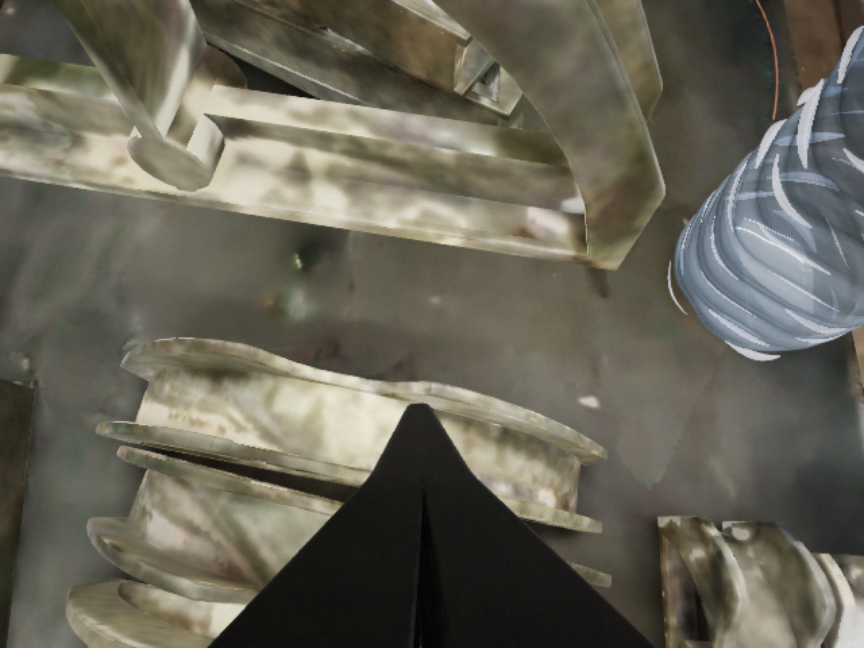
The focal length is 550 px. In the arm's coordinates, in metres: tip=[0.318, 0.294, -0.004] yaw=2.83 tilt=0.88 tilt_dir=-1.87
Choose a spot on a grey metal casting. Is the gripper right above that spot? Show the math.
Grey metal casting: at (204, 147)
Spot straight below the gripper: (419, 450)
Gap right in the image ≈ -0.044 m
Gap up in the image ≈ 0.054 m
Image right, in the arm's axes = (cos(yaw), sin(yaw)) = (cos(2.83), sin(2.83)) = (-0.952, 0.307)
Image up, in the arm's axes = (-sin(yaw), cos(yaw)) = (-0.307, -0.952)
Move = gap right * image right + gap up * image up = -0.044 * (-0.952, 0.307) + 0.054 * (-0.307, -0.952) = (0.025, -0.065) m
Goal = tip + move = (0.318, 0.294) + (0.025, -0.065) = (0.343, 0.229) m
Distance to move = sqrt(0.025^2 + (-0.065)^2) = 0.070 m
Lined up (within 0.02 m)? 0.070 >= 0.02, so no
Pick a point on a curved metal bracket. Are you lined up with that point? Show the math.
Curved metal bracket: at (180, 402)
Spot straight below the gripper: (419, 450)
Gap right in the image ≈ -0.077 m
Gap up in the image ≈ 0.018 m
Image right, in the arm's axes = (cos(yaw), sin(yaw)) = (cos(2.83), sin(2.83)) = (-0.952, 0.307)
Image up, in the arm's axes = (-sin(yaw), cos(yaw)) = (-0.307, -0.952)
Move = gap right * image right + gap up * image up = -0.077 * (-0.952, 0.307) + 0.018 * (-0.307, -0.952) = (0.068, -0.041) m
Goal = tip + move = (0.318, 0.294) + (0.068, -0.041) = (0.386, 0.253) m
Distance to move = sqrt(0.068^2 + (-0.041)^2) = 0.079 m
Lined up (within 0.02 m)? 0.079 >= 0.02, so no
